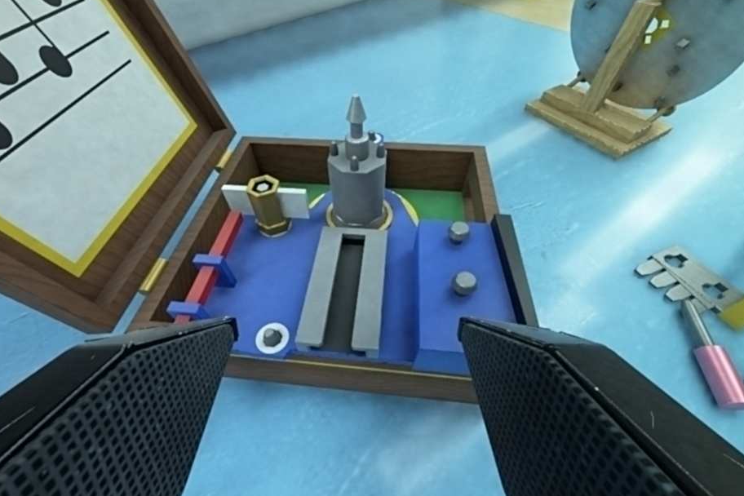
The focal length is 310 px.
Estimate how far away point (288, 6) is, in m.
0.472
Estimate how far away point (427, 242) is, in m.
0.122
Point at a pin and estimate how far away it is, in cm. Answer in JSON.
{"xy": [739, 396], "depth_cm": 13.8}
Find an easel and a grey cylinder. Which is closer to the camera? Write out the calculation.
Easel: at (639, 128), depth ≈ 25.4 cm
Grey cylinder: at (348, 194), depth ≈ 13.4 cm
Comparison: 13.4 < 25.4
Closer: grey cylinder
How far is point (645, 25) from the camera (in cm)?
22.1
